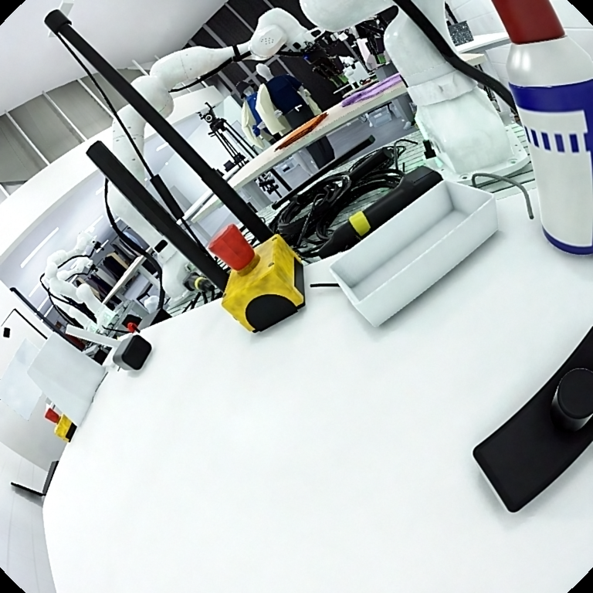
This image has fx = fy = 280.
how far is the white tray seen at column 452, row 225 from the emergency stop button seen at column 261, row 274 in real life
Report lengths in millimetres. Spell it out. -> one hundred sixty-five millimetres
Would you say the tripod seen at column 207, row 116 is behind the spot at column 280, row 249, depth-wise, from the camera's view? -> yes
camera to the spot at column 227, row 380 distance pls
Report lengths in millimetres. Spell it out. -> two hundred forty-nine millimetres
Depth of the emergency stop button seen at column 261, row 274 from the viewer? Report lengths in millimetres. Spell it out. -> two hundred thirty-three millimetres
